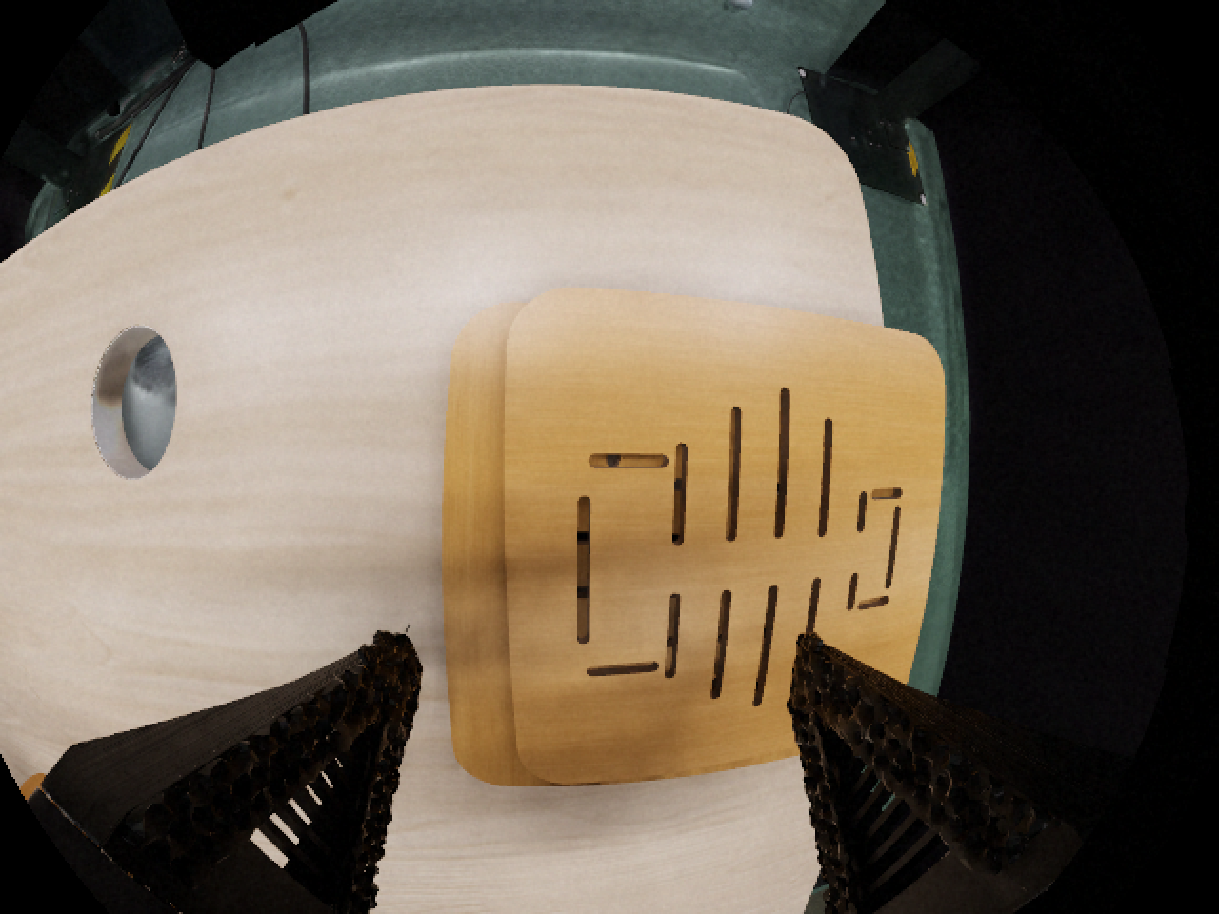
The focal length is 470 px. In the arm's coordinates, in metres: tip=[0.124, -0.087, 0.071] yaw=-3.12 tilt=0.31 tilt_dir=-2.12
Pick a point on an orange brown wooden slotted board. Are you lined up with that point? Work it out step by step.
Orange brown wooden slotted board: at (629, 718)
Where the gripper would land: (587, 622)
Error right in the image ~ 0.011 m
Error up in the image ~ -0.030 m
Image right, in the arm's axes = (cos(yaw), sin(yaw)) = (cos(-3.12), sin(-3.12)) = (-1.000, -0.022)
Image up, in the arm's axes = (-sin(yaw), cos(yaw)) = (0.022, -1.000)
Move = error right * image right + error up * image up = 0.011 * (-1.000, -0.022) + (-0.030) * (0.022, -1.000) = (-0.012, 0.030) m
Target = tip + move = (0.124, -0.087) + (-0.012, 0.030) = (0.112, -0.057) m
Length of the move = sqrt((-0.012)**2 + 0.030**2) = 0.032 m
Lined up (within 0.02 m)? 0.032 >= 0.02, so no
